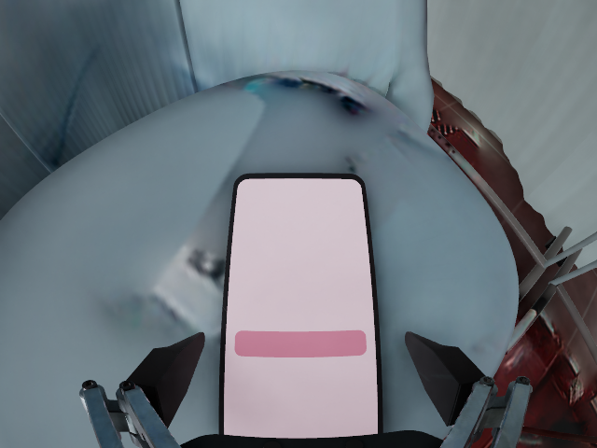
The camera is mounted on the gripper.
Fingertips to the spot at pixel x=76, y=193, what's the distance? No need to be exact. 8 in
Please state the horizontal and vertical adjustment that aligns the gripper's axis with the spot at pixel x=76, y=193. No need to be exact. Left 7 in; up 3 in
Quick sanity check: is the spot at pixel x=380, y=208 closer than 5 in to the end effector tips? Yes
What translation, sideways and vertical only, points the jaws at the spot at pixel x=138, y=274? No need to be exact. Left 4 in; up 1 in
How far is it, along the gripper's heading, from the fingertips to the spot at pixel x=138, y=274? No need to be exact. 1 in
